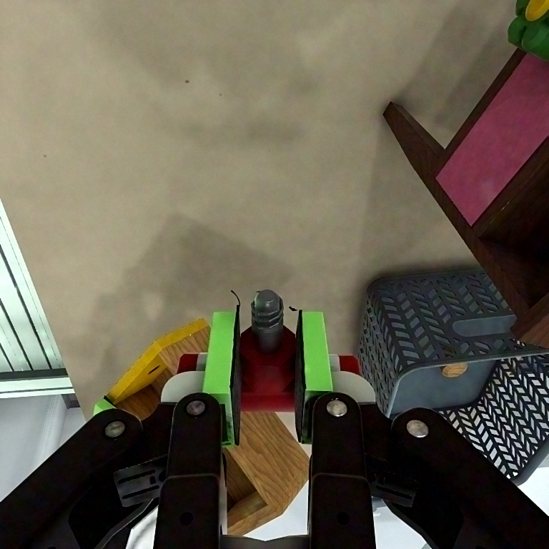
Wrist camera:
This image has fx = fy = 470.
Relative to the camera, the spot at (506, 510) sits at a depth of 93 millimetres.
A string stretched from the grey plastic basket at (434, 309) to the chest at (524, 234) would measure 222 millimetres.
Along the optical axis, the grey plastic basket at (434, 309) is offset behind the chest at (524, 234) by 213 millimetres.
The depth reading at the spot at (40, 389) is 782 millimetres.
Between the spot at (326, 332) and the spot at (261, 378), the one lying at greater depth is the spot at (326, 332).
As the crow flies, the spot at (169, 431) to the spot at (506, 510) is 77 millimetres.
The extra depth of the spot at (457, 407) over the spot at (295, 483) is 390 millimetres.
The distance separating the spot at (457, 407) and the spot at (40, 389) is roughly 676 millimetres.
